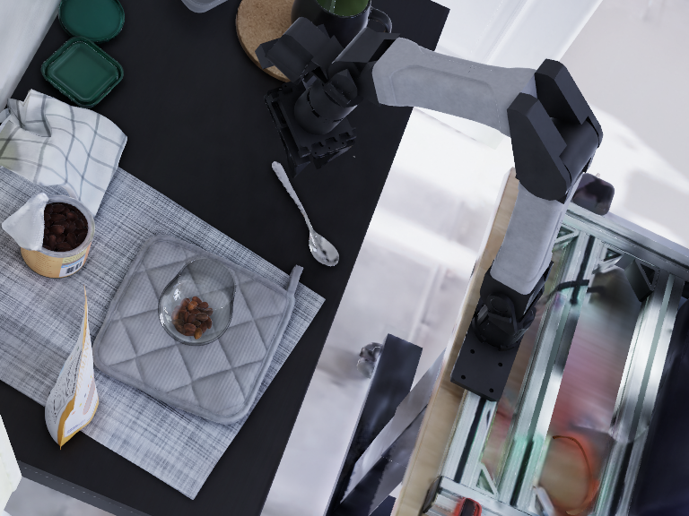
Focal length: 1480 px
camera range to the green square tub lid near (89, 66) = 2.0 meters
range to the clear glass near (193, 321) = 1.8 meters
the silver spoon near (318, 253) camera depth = 2.0 meters
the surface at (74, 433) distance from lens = 1.7 meters
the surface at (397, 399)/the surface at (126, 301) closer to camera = the surface at (126, 301)
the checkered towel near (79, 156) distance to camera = 1.9 meters
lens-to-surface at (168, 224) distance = 1.9 meters
